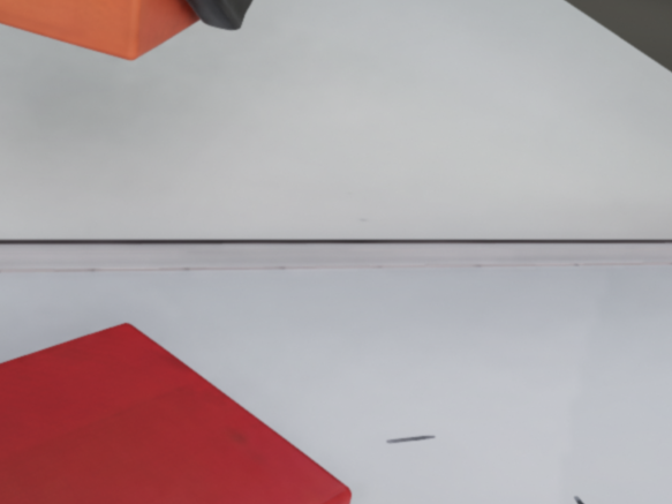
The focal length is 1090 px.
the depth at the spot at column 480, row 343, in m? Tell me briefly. Depth: 0.283 m.
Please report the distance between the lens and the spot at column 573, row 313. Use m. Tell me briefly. The depth is 0.307 m.
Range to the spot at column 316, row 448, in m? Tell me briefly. I'd say 0.232 m.
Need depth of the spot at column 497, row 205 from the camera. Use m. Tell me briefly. It's roughly 0.405 m from the lens.
